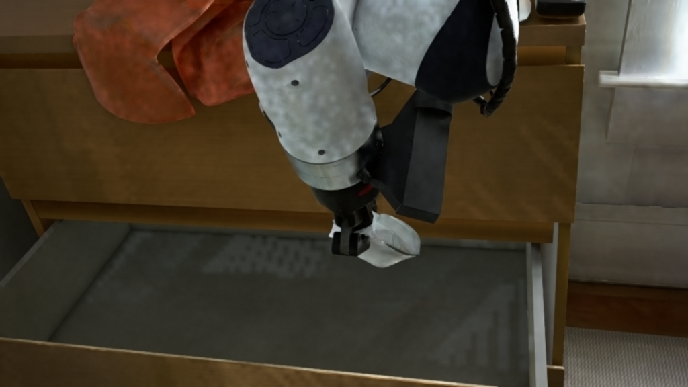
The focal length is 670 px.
I wonder if the tissue at x=405, y=240 is further away from the camera than the point at x=322, y=256. Answer yes or no.
Answer: no
In this picture, how far from the camera is the point at x=365, y=200, in cm? Round it.
Answer: 64 centimetres
the depth at the point at x=549, y=195, in cm? Round it.
Answer: 80 centimetres
Estimate the distance that separates the tissue at x=405, y=240 and the point at x=477, y=299. Measure in cm. Round it.
Answer: 30 centimetres
What's the camera's distance to the point at x=477, y=299, in cm? Round it.
Answer: 100 centimetres
For the point at x=306, y=3 and the point at x=178, y=15, whose distance to the camera is larger?
Answer: the point at x=178, y=15
Need depth of the point at x=619, y=115 from the camera. Measure in cm. Round it.
Answer: 121 centimetres
